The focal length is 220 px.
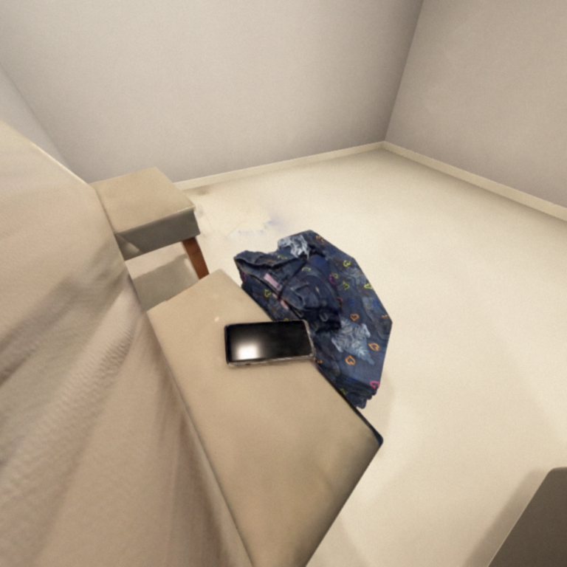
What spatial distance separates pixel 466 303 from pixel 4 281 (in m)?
1.465

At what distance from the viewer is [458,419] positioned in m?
0.753

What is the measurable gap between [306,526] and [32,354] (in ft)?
1.110

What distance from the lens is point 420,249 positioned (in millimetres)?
1357

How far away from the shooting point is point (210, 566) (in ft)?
0.643

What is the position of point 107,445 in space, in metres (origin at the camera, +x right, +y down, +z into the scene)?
(-0.162, 0.149, 0.203)

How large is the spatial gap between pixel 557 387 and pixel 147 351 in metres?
1.345

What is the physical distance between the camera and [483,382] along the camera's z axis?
0.834 metres

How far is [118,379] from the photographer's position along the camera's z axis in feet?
0.879

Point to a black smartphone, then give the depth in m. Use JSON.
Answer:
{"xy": [285, 337], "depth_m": 0.402}

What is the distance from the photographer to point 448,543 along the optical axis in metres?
0.569

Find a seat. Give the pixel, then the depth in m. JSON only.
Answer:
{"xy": [306, 468], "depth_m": 0.284}

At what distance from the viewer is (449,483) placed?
0.645 metres

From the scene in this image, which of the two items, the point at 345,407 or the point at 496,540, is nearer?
the point at 345,407

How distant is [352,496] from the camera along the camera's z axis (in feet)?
2.068

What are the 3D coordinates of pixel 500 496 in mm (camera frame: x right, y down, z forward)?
(616, 604, 626)

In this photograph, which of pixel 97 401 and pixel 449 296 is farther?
pixel 449 296

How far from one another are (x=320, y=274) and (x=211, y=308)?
1.385ft
